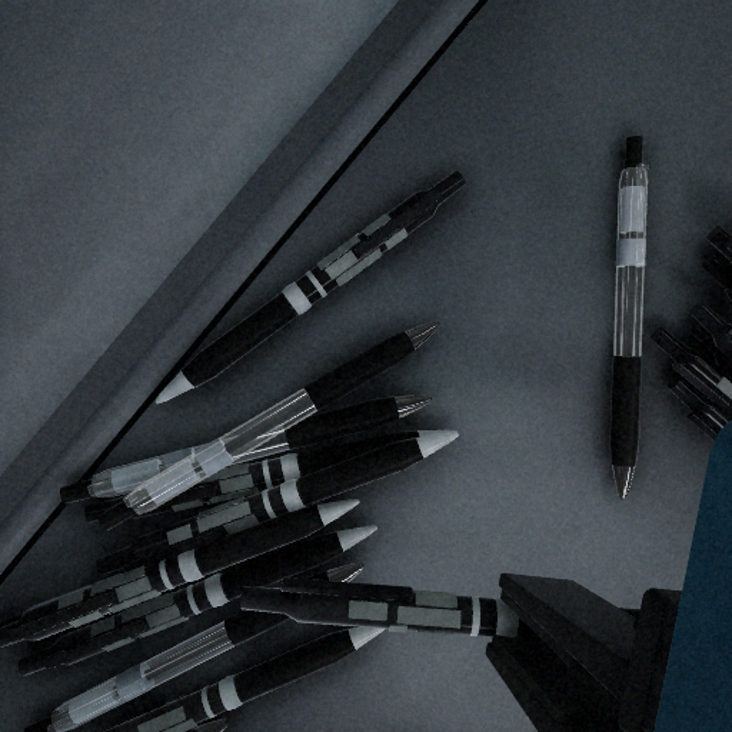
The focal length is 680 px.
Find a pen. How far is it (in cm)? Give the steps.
Location: (634, 172)
Edge pixels: (622, 500), (635, 136)
Apparent size = √((635 − 622)² + (500 − 136)²) = 364 px
Actual size ≈ 14.1 cm
Distance = focal length × actual size ÷ apparent size = 680 × 14.1 ÷ 364 = 26.3 cm
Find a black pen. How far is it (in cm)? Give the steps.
Location: (166, 611)
Edge pixels: (18, 669), (377, 526)
Apparent size = √((377 − 18)² + (669 − 526)²) = 386 px
Actual size ≈ 14.2 cm
Distance = focal length × actual size ÷ apparent size = 680 × 14.2 ÷ 386 = 25.0 cm
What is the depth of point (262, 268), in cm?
25.7
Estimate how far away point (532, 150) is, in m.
0.263
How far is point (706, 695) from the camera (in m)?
0.101
